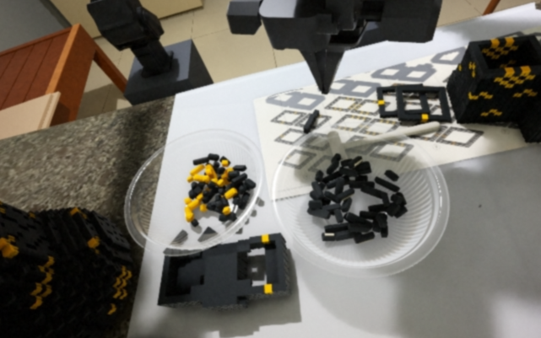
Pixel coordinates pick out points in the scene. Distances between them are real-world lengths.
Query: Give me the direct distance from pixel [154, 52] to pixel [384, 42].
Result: 0.430 m.
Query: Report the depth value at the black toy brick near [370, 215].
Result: 0.301 m.
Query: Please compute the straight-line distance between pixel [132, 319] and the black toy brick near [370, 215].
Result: 0.288 m.
